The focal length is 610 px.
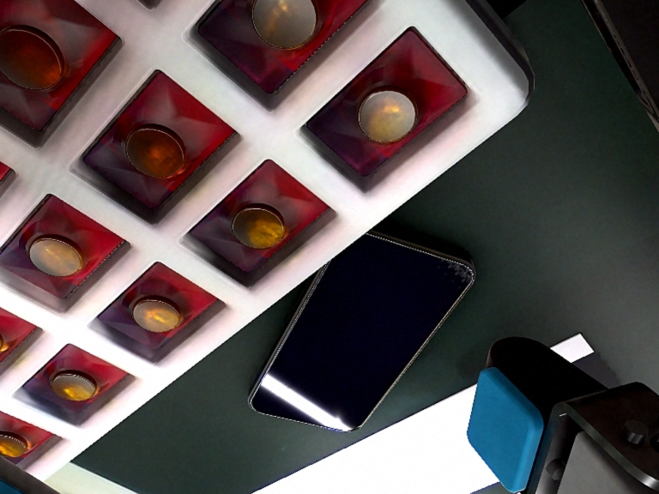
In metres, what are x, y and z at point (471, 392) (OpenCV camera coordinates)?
(0.091, 0.093, 0.392)

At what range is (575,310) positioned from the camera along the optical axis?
350 mm

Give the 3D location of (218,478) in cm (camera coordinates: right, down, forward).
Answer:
(-8.1, 16.9, 44.8)

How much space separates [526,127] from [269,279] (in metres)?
0.133

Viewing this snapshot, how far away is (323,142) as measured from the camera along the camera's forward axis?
0.231 m

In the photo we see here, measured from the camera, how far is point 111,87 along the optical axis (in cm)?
20.6

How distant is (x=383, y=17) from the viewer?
7.66 inches

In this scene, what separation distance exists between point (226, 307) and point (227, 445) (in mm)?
186

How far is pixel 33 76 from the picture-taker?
0.663 feet

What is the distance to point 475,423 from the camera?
5.39 inches

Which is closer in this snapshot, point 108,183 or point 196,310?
point 108,183

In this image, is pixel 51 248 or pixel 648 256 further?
pixel 648 256

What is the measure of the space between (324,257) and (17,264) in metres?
0.130

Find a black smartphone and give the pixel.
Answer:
[327,384]

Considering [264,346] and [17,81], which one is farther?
[264,346]

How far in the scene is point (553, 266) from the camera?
328mm

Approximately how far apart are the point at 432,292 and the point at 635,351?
0.488ft

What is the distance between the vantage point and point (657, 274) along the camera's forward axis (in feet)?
1.100
